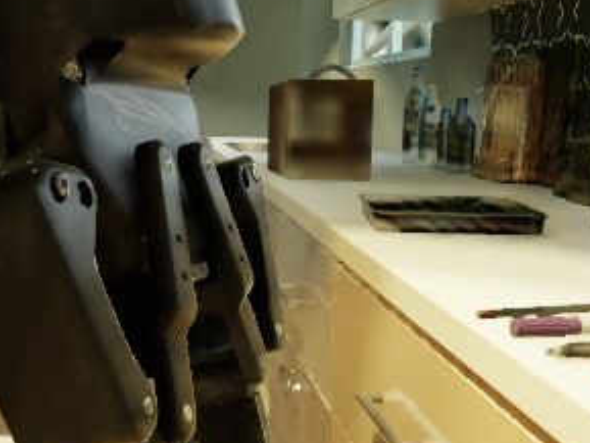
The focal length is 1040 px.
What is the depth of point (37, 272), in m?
0.191
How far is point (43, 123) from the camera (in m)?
0.220
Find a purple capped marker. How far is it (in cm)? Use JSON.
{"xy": [548, 329], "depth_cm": 77.8}
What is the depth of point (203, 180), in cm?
25.8
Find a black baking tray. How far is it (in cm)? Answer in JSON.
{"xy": [403, 205], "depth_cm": 168.6}
